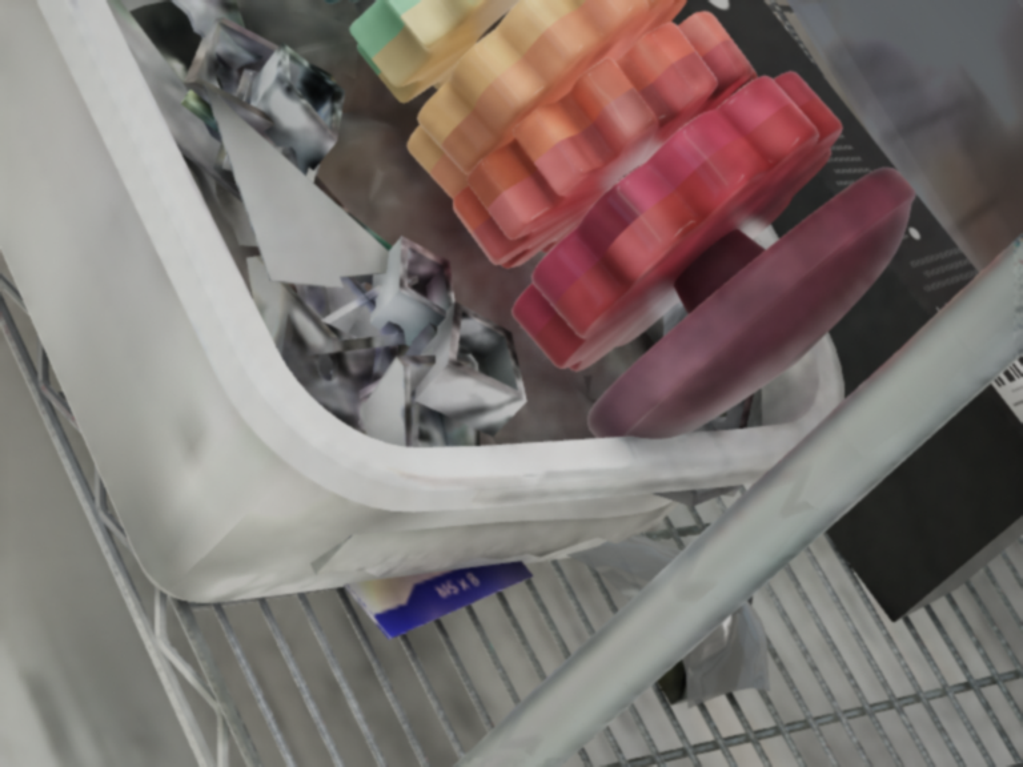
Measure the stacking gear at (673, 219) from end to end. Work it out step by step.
Actual span ≈ 14.2 cm
Endpoints: (532, 340), (817, 97)
Span in pixels = √((817 − 532)² + (340 − 97)²) = 375 px
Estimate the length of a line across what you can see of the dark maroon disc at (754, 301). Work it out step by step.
Actual span ≈ 14.1 cm
Endpoints: (620, 436), (889, 167)
Span in pixels = √((889 − 620)² + (436 − 167)²) = 380 px
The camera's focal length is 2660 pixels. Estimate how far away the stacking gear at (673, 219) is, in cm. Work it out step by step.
Depth = focal length × actual span ÷ span in pixels = 2660 × 14.2 ÷ 375 = 100.7 cm
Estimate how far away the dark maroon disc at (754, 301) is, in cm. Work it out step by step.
Depth = focal length × actual span ÷ span in pixels = 2660 × 14.1 ÷ 380 = 98.7 cm
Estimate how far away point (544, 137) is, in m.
0.97
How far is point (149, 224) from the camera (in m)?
0.93
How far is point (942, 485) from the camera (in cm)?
122.8
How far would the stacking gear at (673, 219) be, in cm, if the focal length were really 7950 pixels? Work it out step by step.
Depth = focal length × actual span ÷ span in pixels = 7950 × 14.2 ÷ 375 = 301.0 cm
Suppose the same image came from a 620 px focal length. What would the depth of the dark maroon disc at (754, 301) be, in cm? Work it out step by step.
Depth = focal length × actual span ÷ span in pixels = 620 × 14.1 ÷ 380 = 23.0 cm
